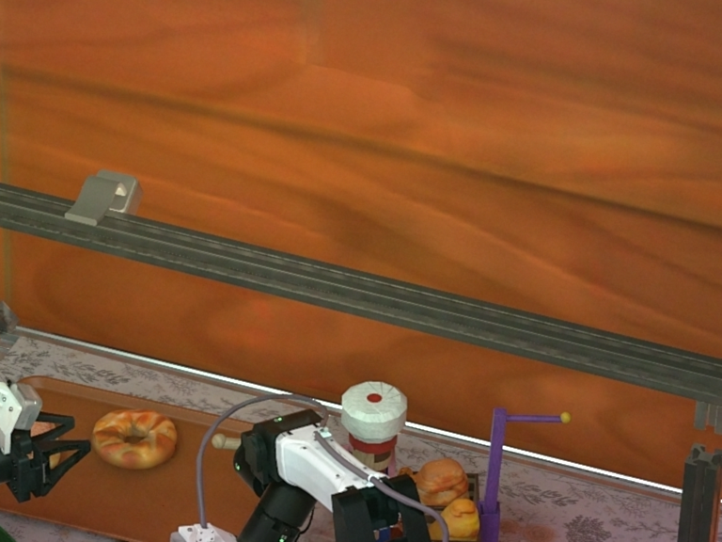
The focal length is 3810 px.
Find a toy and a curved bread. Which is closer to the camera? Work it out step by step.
Toy: at (371, 414), depth ~ 433.9 cm
Curved bread: at (120, 422), depth ~ 480.6 cm
Compare the depths: 433.9 < 480.6
Closer: toy
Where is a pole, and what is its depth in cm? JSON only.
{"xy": [492, 467], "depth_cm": 441.1}
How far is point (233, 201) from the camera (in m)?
4.806
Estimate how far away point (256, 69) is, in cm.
467.9
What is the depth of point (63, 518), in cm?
469.2
